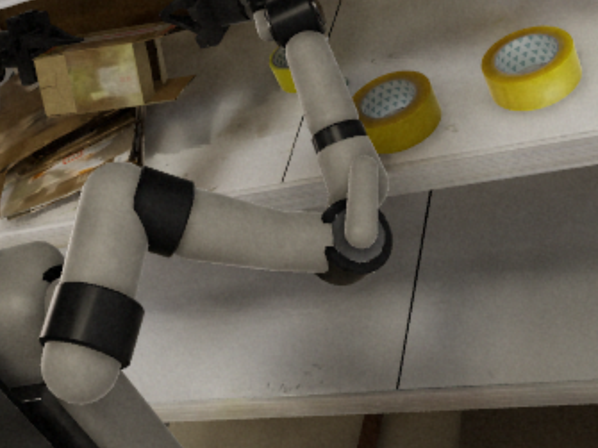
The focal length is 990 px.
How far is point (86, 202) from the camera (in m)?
1.04
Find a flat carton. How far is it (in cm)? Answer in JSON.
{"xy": [75, 175], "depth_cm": 156.7}
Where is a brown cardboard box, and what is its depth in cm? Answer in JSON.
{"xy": [79, 75], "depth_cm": 138.0}
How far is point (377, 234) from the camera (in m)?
1.10
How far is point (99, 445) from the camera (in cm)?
112.4
